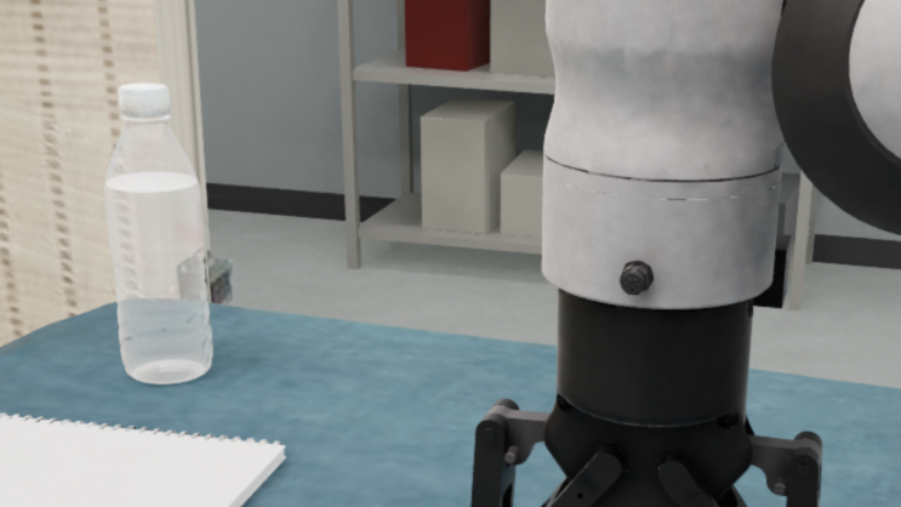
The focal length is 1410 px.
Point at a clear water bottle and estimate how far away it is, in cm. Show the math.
Location: (152, 262)
Opposite edges: (145, 117), (169, 383)
Size in the image = √((169 - 145)² + (383 - 117)²) = 267 px
True size ≈ 18.4 cm
Distance from the camera = focal length · true size / size in the image = 1410 · 18.4 / 267 = 97.2 cm
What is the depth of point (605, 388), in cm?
52.1
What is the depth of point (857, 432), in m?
0.972
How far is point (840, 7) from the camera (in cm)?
38.1
